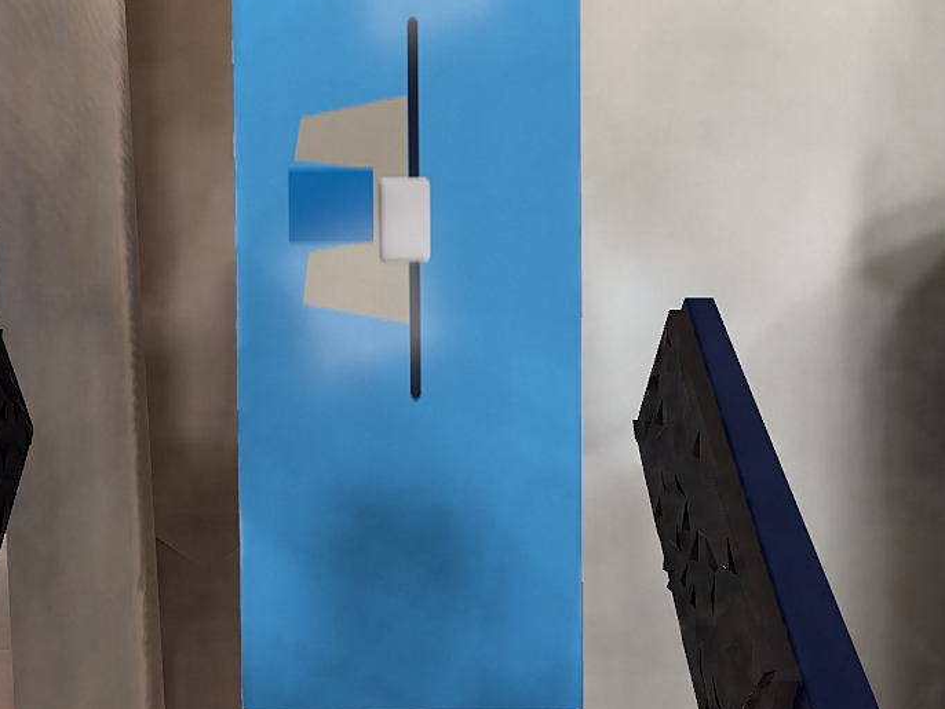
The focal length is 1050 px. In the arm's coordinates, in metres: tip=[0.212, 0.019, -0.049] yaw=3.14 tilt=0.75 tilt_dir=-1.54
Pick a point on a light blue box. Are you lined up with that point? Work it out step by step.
Light blue box: at (343, 285)
Spot straight below the gripper: (343, 356)
Gap right in the picture ≈ 0.000 m
Gap up in the picture ≈ 0.012 m
Picture right, in the arm's axes = (cos(yaw), sin(yaw)) = (cos(3.14), sin(3.14)) = (-1.000, 0.002)
Picture up, in the arm's axes = (-sin(yaw), cos(yaw)) = (-0.002, -1.000)
Move = gap right · picture right + gap up · picture up = 0.000 · (-1.000, 0.002) + 0.012 · (-0.002, -1.000) = (0.000, -0.012) m
Goal = tip + move = (0.212, 0.019) + (0.000, -0.012) = (0.212, 0.007) m
Distance to move = √(0.000² + (-0.012)²) = 0.012 m
Lined up (within 0.02 m)? 0.012 < 0.02, so yes
